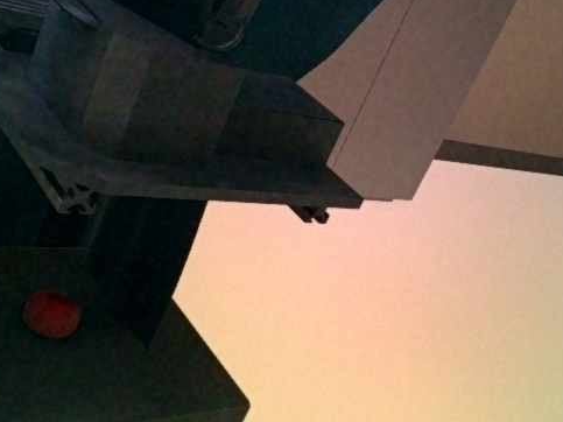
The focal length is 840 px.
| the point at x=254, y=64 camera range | 68.4 cm. |
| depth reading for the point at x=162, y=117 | 45.0 cm. |
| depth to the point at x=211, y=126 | 47.2 cm. |
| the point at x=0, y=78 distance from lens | 48.1 cm. |
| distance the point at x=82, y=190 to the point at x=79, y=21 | 8.8 cm. |
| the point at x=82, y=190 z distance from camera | 43.5 cm. |
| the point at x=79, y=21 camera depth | 43.7 cm. |
